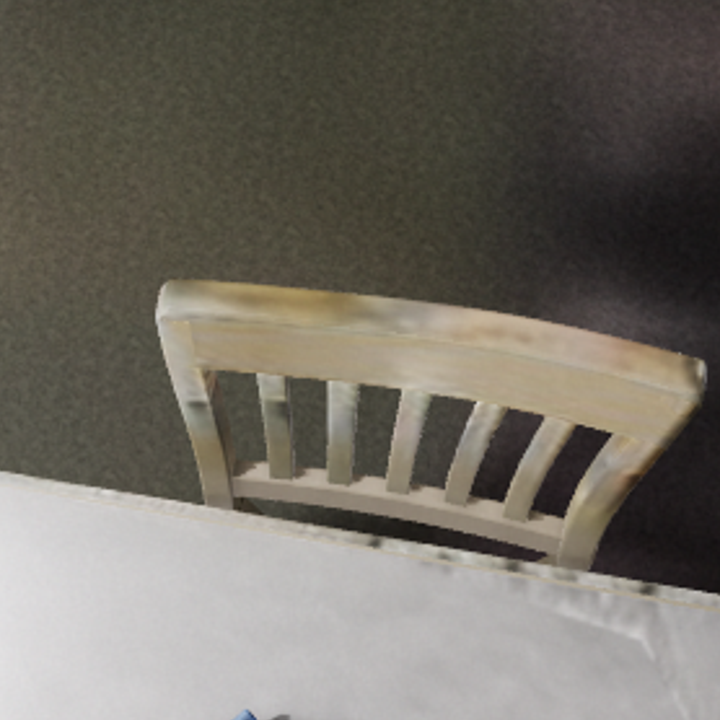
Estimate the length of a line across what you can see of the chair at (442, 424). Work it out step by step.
True size ≈ 41.7 cm
Endpoints: (171, 377), (654, 461)
Size in pixels = √((654 - 171)² + (461 - 377)²) = 490 px
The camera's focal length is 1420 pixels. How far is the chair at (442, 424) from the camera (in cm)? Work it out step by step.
Distance = focal length · true size / size in pixels = 1420 · 41.7 / 490 = 120.8 cm
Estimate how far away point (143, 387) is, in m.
2.06
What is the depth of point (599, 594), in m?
1.18
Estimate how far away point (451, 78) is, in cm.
209.1
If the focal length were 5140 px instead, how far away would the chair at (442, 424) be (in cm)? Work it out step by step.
Distance = focal length · true size / size in pixels = 5140 · 41.7 / 490 = 437.4 cm
